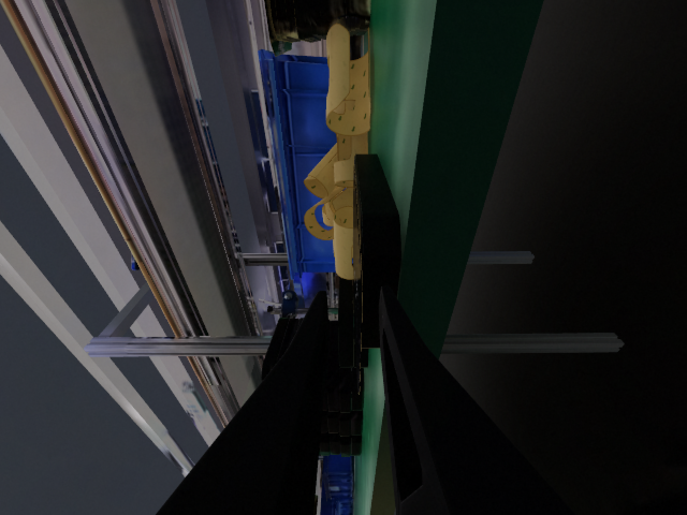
The camera is separated from the spot at pixel [329, 407] by 0.470 m.
Looking through the camera, the black case at pixel [348, 298] is about 0.363 m away.
The distance between the lens and the spot at pixel [436, 397] is 0.060 m.
The straight-line distance between the spot at pixel [329, 407] and the black case at pixel [348, 298] is 0.224 m.
Of the spot at pixel [252, 420] and the spot at pixel [331, 60], the shallower in depth is the spot at pixel [252, 420].
Seen from the camera, the spot at pixel [304, 393] lies at a depth of 0.065 m.
